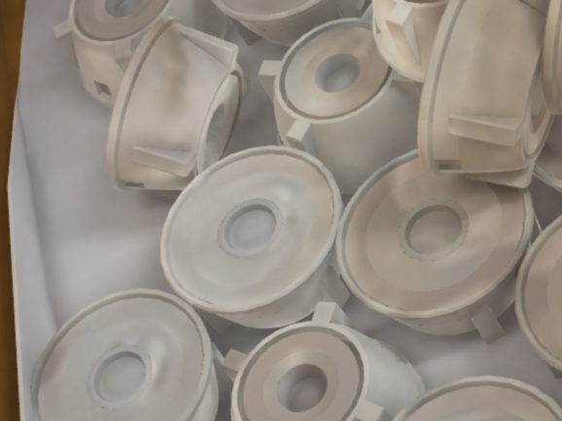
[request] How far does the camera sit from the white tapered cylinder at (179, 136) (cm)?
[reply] approx. 36.4 cm
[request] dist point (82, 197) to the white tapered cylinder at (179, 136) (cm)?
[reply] approx. 4.3 cm
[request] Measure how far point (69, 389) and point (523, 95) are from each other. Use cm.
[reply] approx. 10.6 cm
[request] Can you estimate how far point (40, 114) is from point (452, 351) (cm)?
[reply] approx. 12.7 cm
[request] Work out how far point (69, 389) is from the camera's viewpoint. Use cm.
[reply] approx. 34.9 cm
